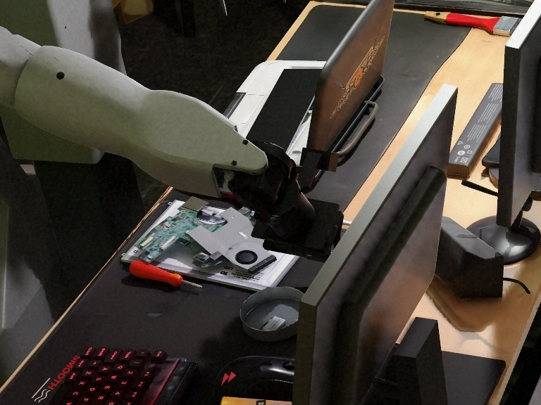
The green laptop motherboard at [249, 250] sits 2.6 m from the camera.
Comparing the black monitor at [354, 294] with the laptop shell at [336, 96], the nearer to the camera is the black monitor.
The camera sees the spot at pixel [76, 373] at a depth of 2.4 m.
Measured from the camera, the spot at pixel [13, 266] is 3.2 m away.
From the viewpoint of this photo, the spot at pixel [347, 85] is 2.7 m away.
Along the camera's viewing axis, the spot at pixel [164, 356] is 2.4 m out.
